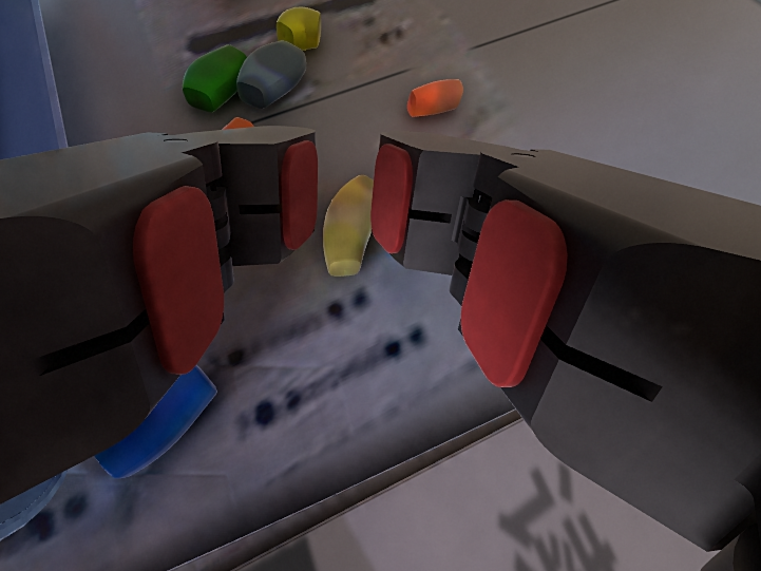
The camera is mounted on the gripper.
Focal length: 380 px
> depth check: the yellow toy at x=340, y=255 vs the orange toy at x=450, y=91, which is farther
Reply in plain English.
Of the yellow toy at x=340, y=255 and the orange toy at x=450, y=91, the one with the larger depth is the orange toy.
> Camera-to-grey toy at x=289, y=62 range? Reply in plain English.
The grey toy at x=289, y=62 sits 8.3 in from the camera.
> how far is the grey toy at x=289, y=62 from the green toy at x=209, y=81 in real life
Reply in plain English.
The green toy at x=209, y=81 and the grey toy at x=289, y=62 are 1.8 in apart.
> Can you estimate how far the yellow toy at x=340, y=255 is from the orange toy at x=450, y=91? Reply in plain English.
The orange toy at x=450, y=91 and the yellow toy at x=340, y=255 are 4.8 in apart.
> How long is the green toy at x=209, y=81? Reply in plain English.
Measured along its longest side, the green toy at x=209, y=81 is about 1.7 in.
